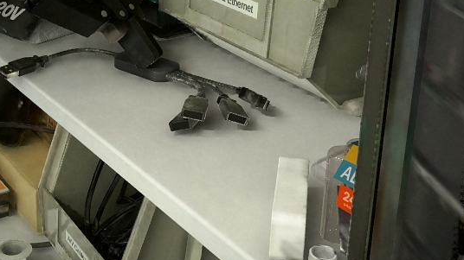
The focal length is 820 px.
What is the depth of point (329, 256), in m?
0.406
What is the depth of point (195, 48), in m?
0.706
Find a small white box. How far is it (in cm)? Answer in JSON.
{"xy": [293, 223], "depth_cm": 39.7}
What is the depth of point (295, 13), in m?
0.546
